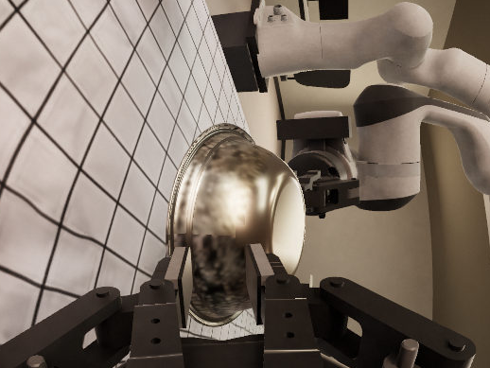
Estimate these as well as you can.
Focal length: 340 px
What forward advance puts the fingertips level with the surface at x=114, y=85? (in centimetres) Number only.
9.8
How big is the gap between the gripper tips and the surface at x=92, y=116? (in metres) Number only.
0.129
